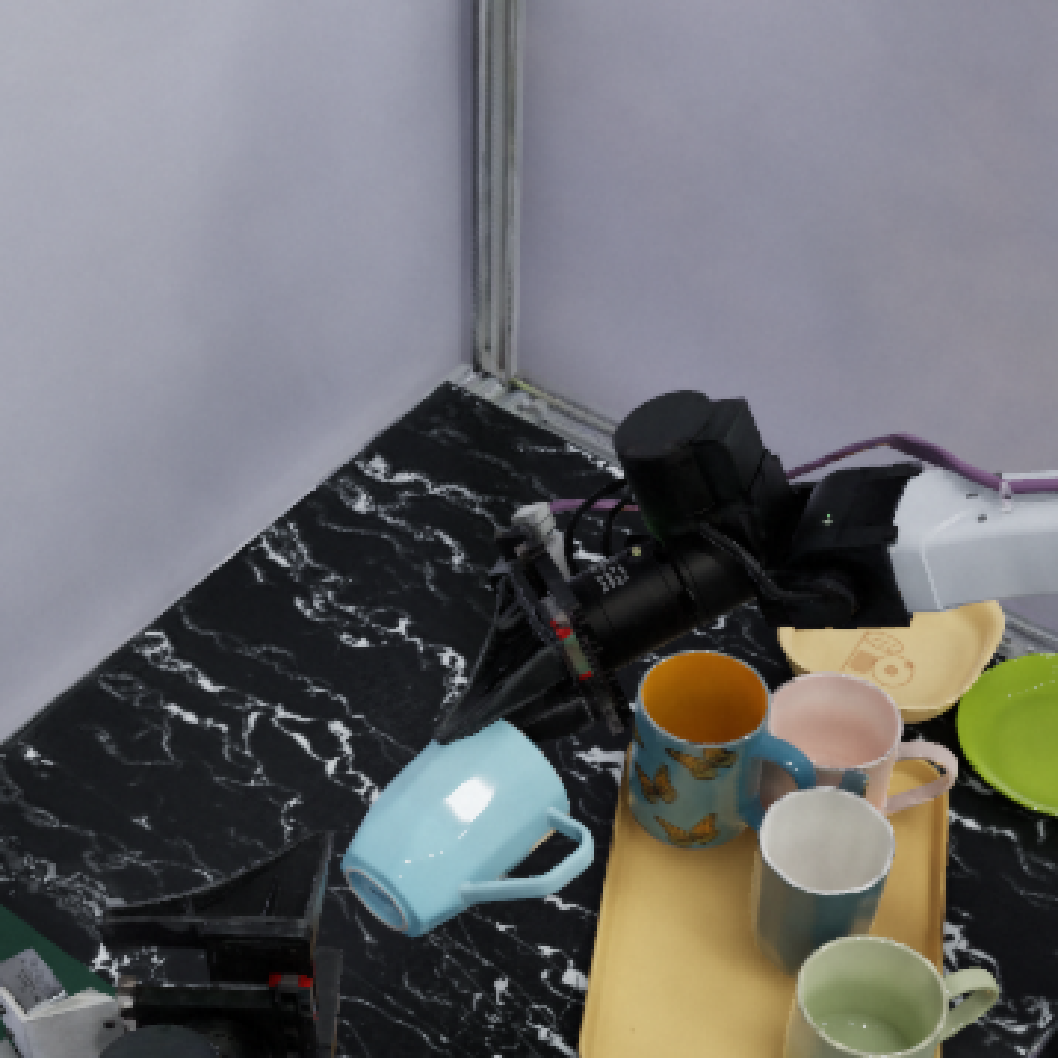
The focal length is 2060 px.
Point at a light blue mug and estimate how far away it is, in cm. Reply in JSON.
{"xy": [495, 781], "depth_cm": 110.1}
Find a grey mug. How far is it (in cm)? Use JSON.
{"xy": [846, 861], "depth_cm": 132.8}
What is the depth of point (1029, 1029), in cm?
130.8
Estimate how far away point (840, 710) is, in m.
1.406
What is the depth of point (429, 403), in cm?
172.3
